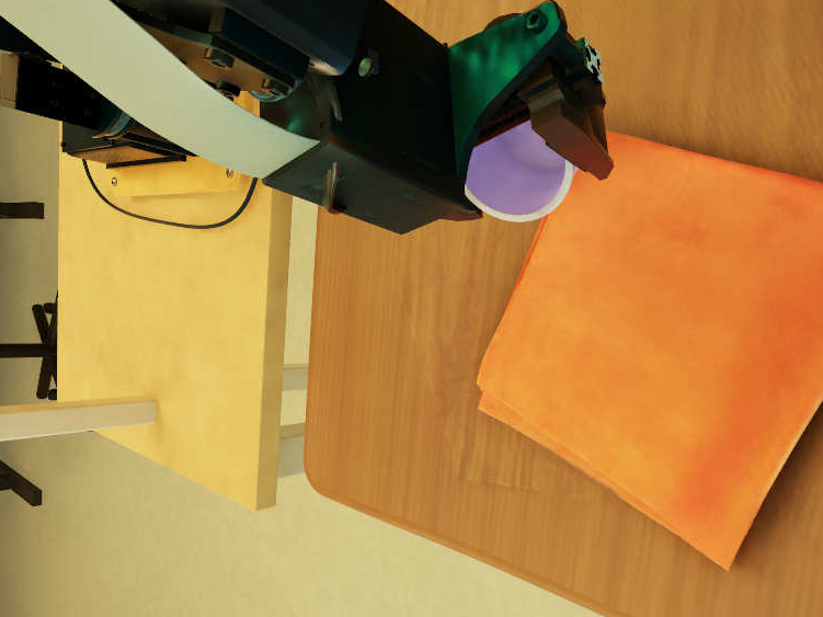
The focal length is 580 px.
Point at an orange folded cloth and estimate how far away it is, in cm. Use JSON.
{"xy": [683, 308], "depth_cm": 24.6}
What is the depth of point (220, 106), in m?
0.116
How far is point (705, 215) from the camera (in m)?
0.237
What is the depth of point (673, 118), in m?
0.252
